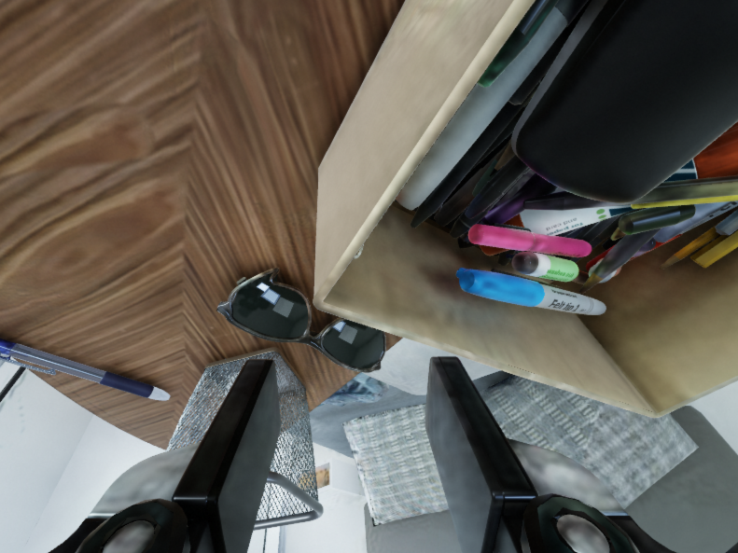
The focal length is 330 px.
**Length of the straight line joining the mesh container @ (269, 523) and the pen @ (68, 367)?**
203 mm.

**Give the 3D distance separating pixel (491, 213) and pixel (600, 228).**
75 mm.

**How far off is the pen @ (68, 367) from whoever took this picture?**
252 mm.

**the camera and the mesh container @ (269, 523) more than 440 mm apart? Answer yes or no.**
No.

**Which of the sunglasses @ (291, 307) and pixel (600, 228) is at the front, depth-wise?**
Pixel (600, 228).

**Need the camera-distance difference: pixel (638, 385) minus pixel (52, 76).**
53 mm.

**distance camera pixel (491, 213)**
157 mm.

